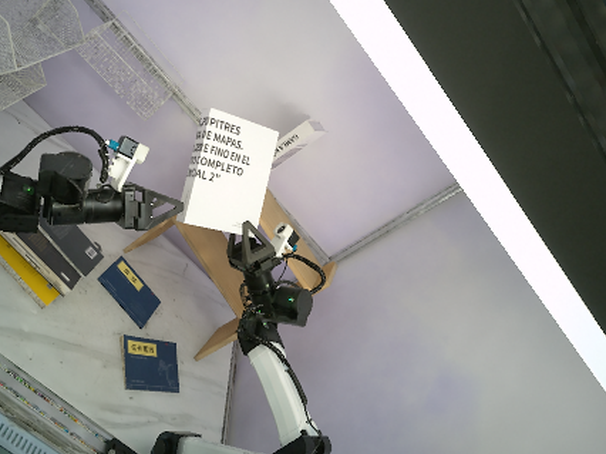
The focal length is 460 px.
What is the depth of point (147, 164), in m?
1.506
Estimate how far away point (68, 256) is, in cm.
112.7
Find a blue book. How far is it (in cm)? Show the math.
Position in the image: (144, 360)
Opposite edges: (149, 338), (149, 391)
Size in pixels = 391 - 338 = 53 px
Actual size ≈ 13.1 cm
Distance = focal length * actual size / size in pixels = 460 * 13.1 / 53 = 113.7 cm
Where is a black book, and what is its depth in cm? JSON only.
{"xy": [34, 248], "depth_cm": 104.7}
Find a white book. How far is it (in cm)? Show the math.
Position in the image: (226, 197)
Opposite edges: (215, 228), (241, 118)
Size in pixels = sqrt((241 - 215)^2 + (228 - 118)^2) = 113 px
Actual size ≈ 21.5 cm
Distance = focal length * actual size / size in pixels = 460 * 21.5 / 113 = 87.5 cm
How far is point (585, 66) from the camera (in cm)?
26.2
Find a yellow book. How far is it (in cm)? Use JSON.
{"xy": [34, 288], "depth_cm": 102.6}
